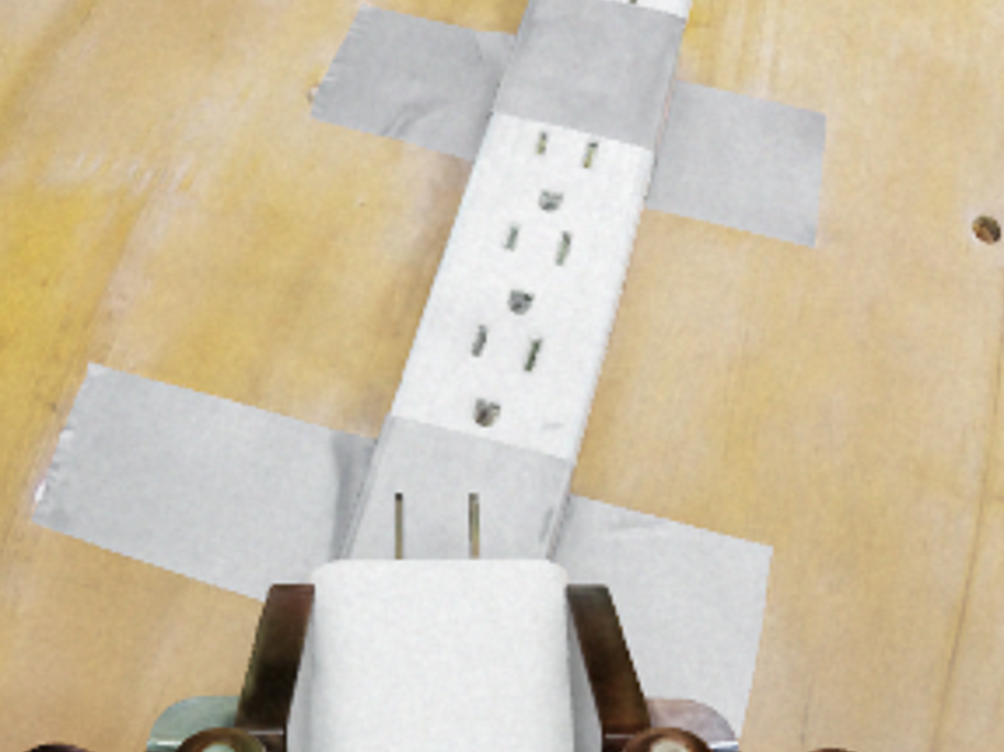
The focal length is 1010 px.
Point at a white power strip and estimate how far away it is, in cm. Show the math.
Pixel: (533, 180)
Edges: (441, 260), (615, 307)
Span in the image = √((615 - 441)² + (307 - 260)²) = 180 px
True span ≈ 4.2 cm
Distance from the camera = focal length × true span / span in the image = 1010 × 4.2 / 180 = 23.6 cm
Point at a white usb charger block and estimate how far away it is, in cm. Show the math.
Pixel: (414, 683)
Edges: (312, 668), (570, 668)
Span in the image = 570 - 312 = 258 px
True span ≈ 3.9 cm
Distance from the camera = focal length × true span / span in the image = 1010 × 3.9 / 258 = 15.3 cm
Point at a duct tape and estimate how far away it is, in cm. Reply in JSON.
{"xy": [715, 148], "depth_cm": 27.1}
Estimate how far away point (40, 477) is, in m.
0.259
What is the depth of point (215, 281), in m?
0.273
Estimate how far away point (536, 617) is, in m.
0.150
